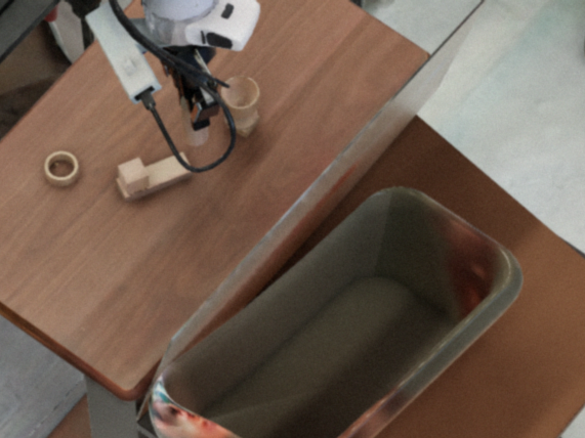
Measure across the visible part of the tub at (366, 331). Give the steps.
True size ≈ 22.2 cm
Edges: (275, 281), (397, 415)
Size in the image = √((397 - 275)² + (415 - 281)²) = 181 px
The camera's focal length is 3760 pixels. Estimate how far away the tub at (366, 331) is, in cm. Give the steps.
Distance = focal length × true size / size in the image = 3760 × 22.2 / 181 = 461.2 cm
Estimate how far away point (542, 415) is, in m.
4.58
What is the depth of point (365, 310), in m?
4.64
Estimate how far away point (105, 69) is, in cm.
463.3
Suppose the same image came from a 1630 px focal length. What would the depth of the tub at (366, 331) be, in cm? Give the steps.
Distance = focal length × true size / size in the image = 1630 × 22.2 / 181 = 199.9 cm
